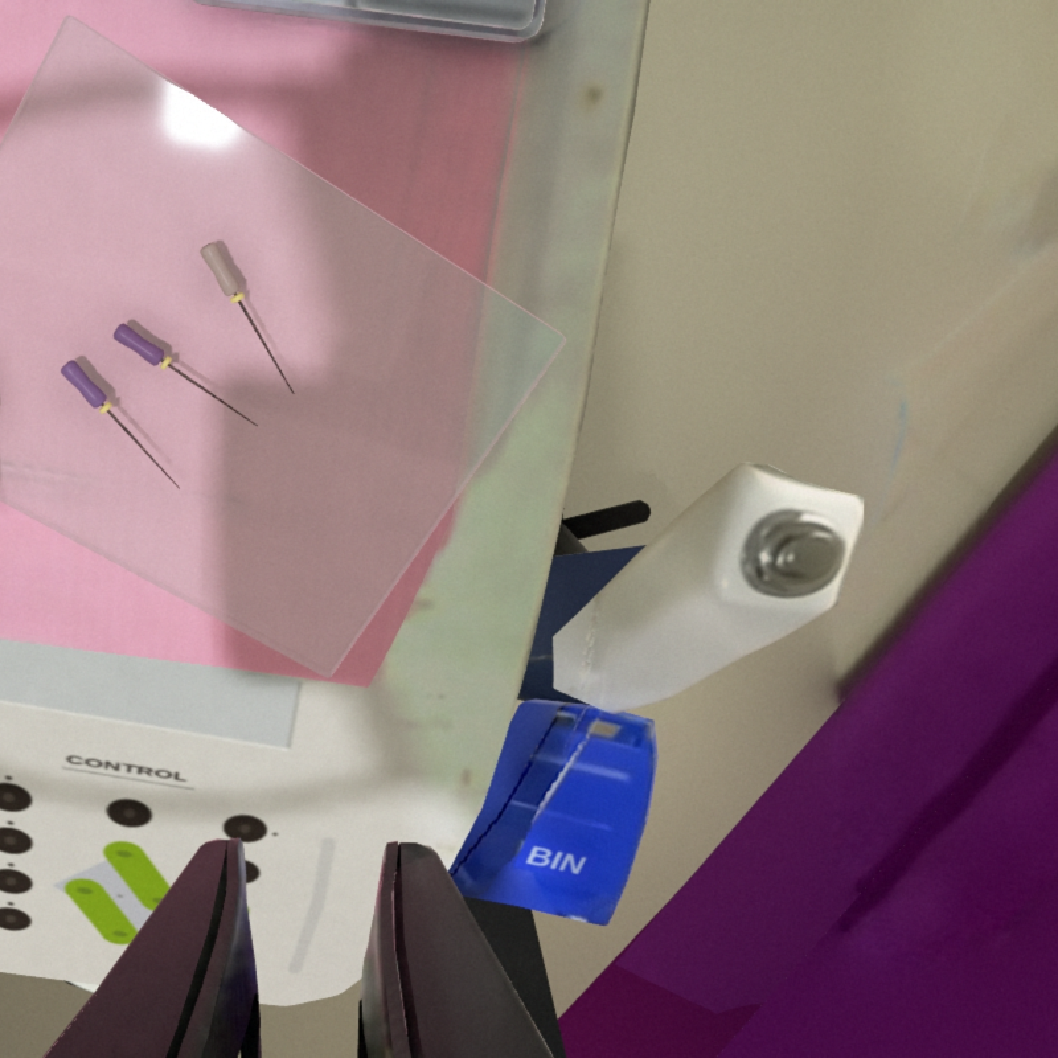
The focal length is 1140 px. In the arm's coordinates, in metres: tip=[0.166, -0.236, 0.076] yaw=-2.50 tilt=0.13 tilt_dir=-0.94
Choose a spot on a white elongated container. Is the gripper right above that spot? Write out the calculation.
White elongated container: pixel (675, 602)
Going straight down, the gripper lands at: (329, 436)
Gap right in the picture ~ 0.086 m
Gap up in the picture ~ -0.049 m
Picture right, in the arm's axes = (cos(yaw), sin(yaw)) = (cos(-2.50), sin(-2.50)) = (-0.801, -0.598)
Picture up, in the arm's axes = (-sin(yaw), cos(yaw)) = (0.598, -0.801)
Move = gap right * picture right + gap up * picture up = 0.086 * (-0.801, -0.598) + (-0.049) * (0.598, -0.801) = (-0.098, -0.012) m
New position = tip + move = (0.166, -0.236) + (-0.098, -0.012) = (0.068, -0.248) m
Distance to move = sqrt((-0.098)**2 + (-0.012)**2) = 0.099 m
Lined up (within 0.02 m)? 0.099 >= 0.02, so no
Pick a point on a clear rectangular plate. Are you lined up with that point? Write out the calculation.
Clear rectangular plate: pixel (132, 212)
Going straight down, the gripper lands at: (329, 436)
Gap right in the picture ~ -0.037 m
Gap up in the picture ~ 0.044 m
Picture right, in the arm's axes = (cos(yaw), sin(yaw)) = (cos(-2.50), sin(-2.50)) = (-0.801, -0.598)
Picture up, in the arm's axes = (-sin(yaw), cos(yaw)) = (0.598, -0.801)
Move = gap right * picture right + gap up * picture up = -0.037 * (-0.801, -0.598) + 0.044 * (0.598, -0.801) = (0.056, -0.013) m
New position = tip + move = (0.166, -0.236) + (0.056, -0.013) = (0.222, -0.249) m
Distance to move = sqrt(0.056**2 + (-0.013)**2) = 0.057 m
Lined up (within 0.02 m)? 0.057 >= 0.02, so no
